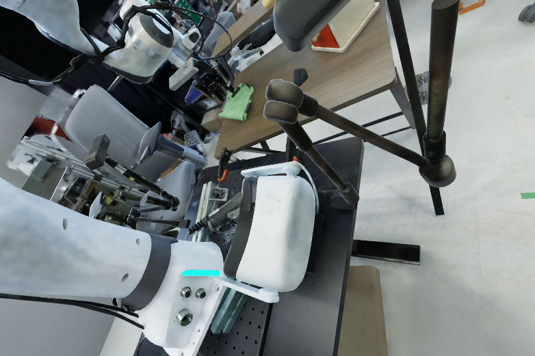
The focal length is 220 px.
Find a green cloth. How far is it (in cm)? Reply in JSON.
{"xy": [239, 105], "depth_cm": 85.8}
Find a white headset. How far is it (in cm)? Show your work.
Position in the image: (268, 251)
Edge pixels: (254, 297), (288, 162)
Apparent size = √((288 − 254)² + (297 − 162)²) = 139 px
Real size ≈ 19.3 cm
Distance from the camera = focal length × real size ÷ apparent size = 220 × 19.3 ÷ 139 = 30.5 cm
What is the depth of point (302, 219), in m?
0.332
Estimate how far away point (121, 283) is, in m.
0.334
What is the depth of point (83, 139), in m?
1.320
